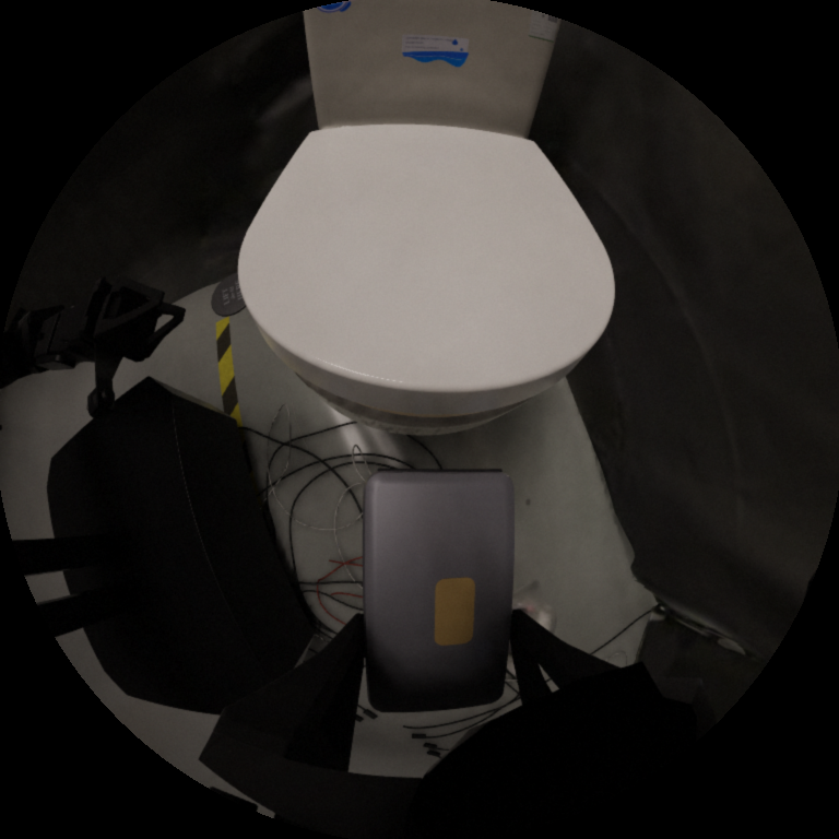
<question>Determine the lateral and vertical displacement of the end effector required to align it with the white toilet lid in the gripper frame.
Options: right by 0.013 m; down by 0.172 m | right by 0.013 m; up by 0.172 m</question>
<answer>right by 0.013 m; up by 0.172 m</answer>
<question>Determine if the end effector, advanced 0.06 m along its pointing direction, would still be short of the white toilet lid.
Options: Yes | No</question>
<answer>Yes</answer>
